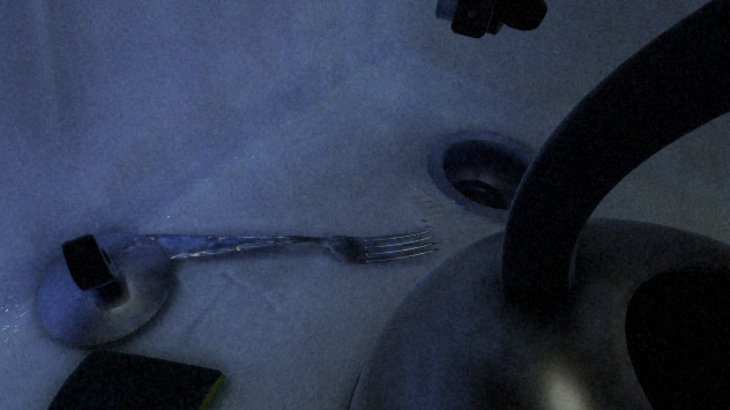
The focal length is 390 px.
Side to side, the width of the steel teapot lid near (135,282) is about 7.5cm.
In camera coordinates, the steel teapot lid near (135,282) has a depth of 22.7cm.
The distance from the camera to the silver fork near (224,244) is 25.7cm.
